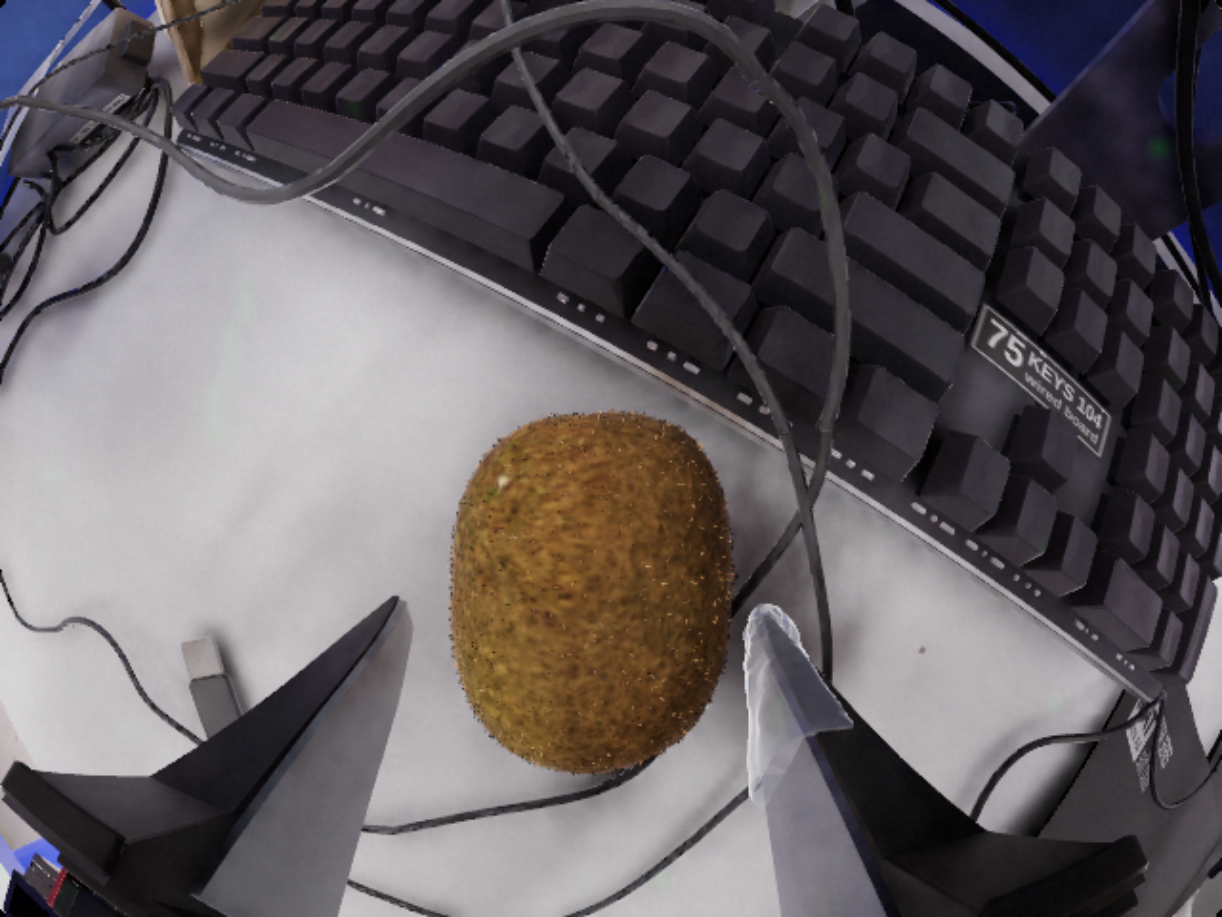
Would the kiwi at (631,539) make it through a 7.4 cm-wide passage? yes
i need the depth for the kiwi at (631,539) 7.9 cm
